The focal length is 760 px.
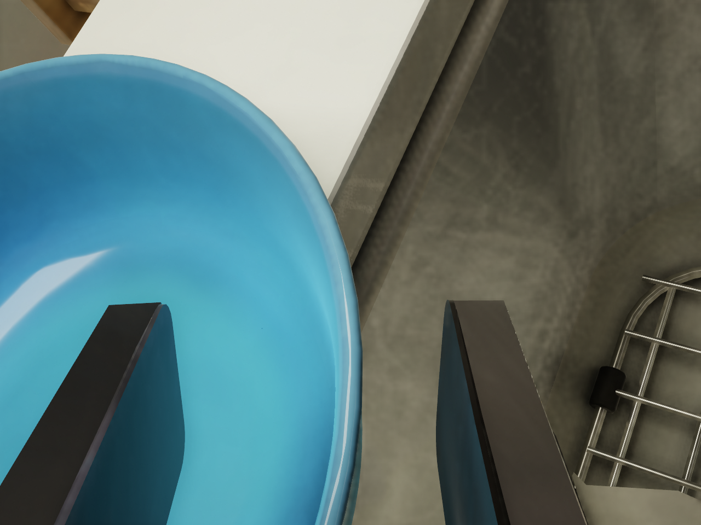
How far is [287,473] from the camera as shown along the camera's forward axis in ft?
0.380

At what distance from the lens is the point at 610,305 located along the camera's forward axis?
1.103ft

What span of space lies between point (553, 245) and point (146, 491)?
0.213 meters

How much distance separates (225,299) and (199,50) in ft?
0.224

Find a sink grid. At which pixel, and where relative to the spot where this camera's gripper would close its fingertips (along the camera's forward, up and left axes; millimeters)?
(602, 396), offset (230, -43, -111)

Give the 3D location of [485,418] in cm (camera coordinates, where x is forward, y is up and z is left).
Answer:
(6.3, -1.3, -1.1)

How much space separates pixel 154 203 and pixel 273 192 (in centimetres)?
4.1

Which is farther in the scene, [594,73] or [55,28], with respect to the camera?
[55,28]

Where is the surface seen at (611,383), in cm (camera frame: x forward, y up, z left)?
(32.0, -5.1, -11.0)

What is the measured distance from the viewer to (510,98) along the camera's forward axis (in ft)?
0.653

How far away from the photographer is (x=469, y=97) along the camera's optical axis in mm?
177

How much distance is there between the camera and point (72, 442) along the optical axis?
61 mm

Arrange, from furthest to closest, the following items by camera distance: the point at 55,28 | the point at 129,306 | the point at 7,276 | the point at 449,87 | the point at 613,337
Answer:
1. the point at 55,28
2. the point at 613,337
3. the point at 449,87
4. the point at 7,276
5. the point at 129,306

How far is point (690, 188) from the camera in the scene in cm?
31.6

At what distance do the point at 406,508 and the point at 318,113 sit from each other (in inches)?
4.30

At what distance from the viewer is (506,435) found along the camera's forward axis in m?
0.061

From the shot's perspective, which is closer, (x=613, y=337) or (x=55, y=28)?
(x=613, y=337)

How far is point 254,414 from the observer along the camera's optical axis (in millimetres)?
123
